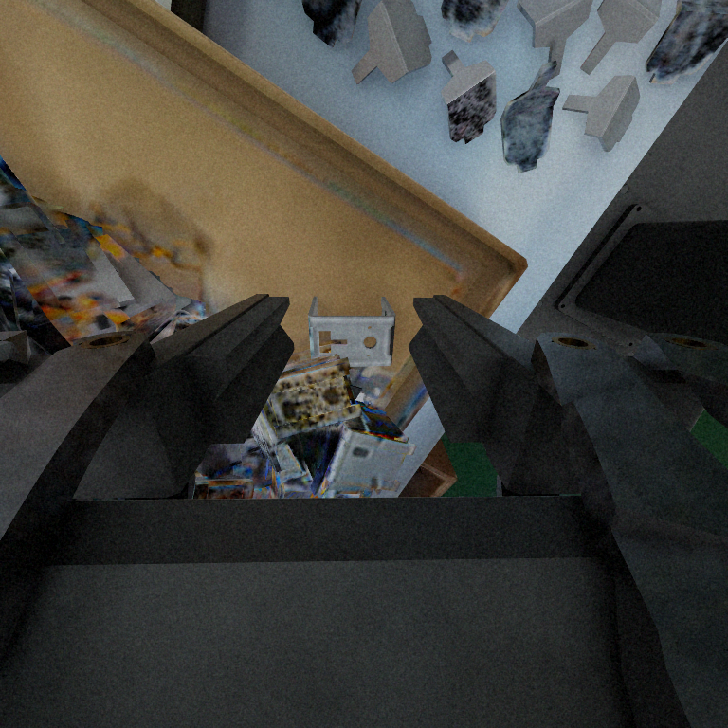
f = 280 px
How far back from the lens is the surface at (374,24)?
a) 17.3 centimetres
b) 29.9 centimetres
c) 10.1 centimetres
=> c
the surface at (1,480) vs the surface at (215,331), which is further away
a) the surface at (215,331)
b) the surface at (1,480)
=> a
Tell me the distance from the viewpoint to the surface at (41,3).
a) 5.0 centimetres
b) 27.6 centimetres
c) 8.8 centimetres
d) 15.6 centimetres
=> c
What is the direct line distance between the surface at (69,26) and the surface at (41,3), in cm?
=> 0.8 centimetres.
Could you estimate how far the surface at (161,115) is from the camera?
a) 6.2 centimetres
b) 10.0 centimetres
=> b
Let me know the depth of the surface at (69,26).
a) 4.8 centimetres
b) 2.6 centimetres
c) 1.4 centimetres
d) 9.0 centimetres
=> d
